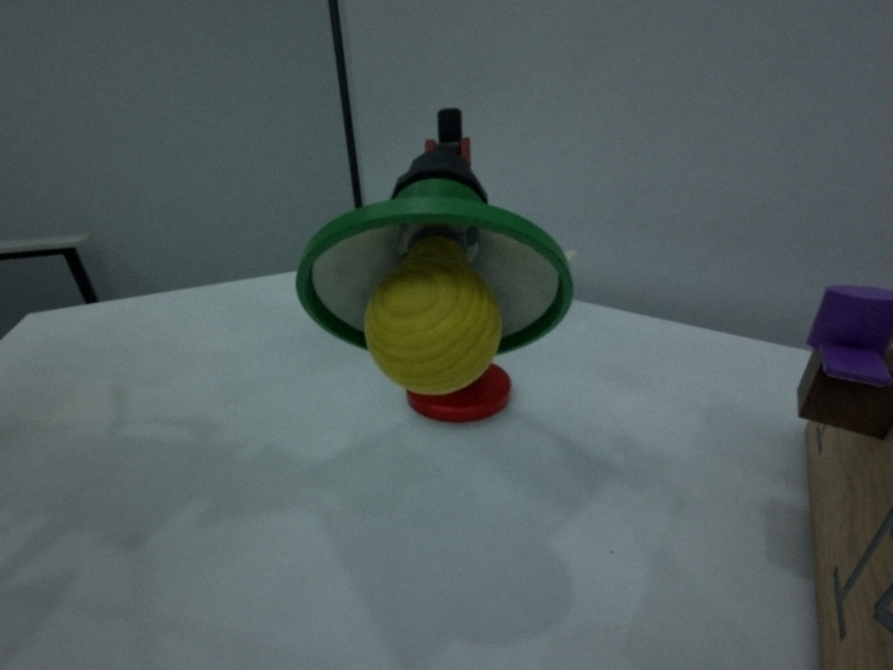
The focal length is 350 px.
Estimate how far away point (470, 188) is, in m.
0.105
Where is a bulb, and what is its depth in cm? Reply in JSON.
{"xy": [424, 339], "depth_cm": 7.9}
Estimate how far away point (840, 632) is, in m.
0.112
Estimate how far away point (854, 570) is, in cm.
11.5
